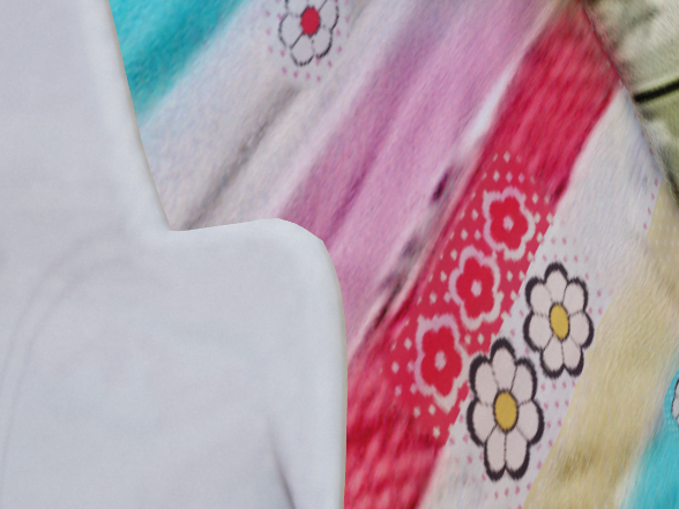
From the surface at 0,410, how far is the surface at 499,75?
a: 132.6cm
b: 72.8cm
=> b
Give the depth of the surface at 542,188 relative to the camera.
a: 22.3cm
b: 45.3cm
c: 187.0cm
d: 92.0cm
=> d
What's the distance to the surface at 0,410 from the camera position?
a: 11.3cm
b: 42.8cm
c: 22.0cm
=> c
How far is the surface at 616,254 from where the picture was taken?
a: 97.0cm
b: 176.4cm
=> a
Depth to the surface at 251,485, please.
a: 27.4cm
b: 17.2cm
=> b
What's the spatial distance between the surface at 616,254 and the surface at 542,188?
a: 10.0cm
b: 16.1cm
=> a
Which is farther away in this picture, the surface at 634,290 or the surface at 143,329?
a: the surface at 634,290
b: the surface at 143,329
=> a
